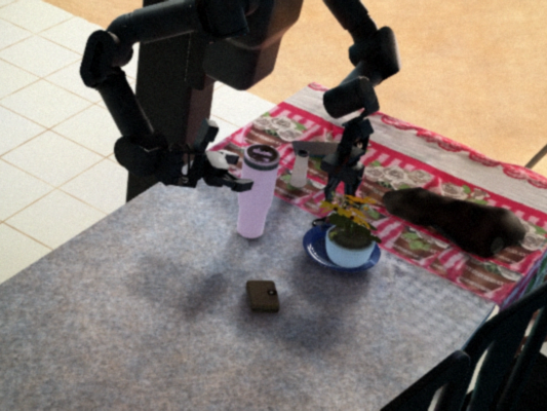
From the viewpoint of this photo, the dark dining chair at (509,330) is 7.4 ft away.
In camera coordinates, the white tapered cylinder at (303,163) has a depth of 10.0 ft.
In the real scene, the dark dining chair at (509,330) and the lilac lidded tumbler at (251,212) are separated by 2.6 ft, point to point.
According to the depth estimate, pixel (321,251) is 9.4 ft from the camera.
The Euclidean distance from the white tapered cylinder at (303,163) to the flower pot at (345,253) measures 1.3 ft.
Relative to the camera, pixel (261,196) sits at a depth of 9.1 ft.
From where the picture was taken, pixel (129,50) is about 9.0 ft away.
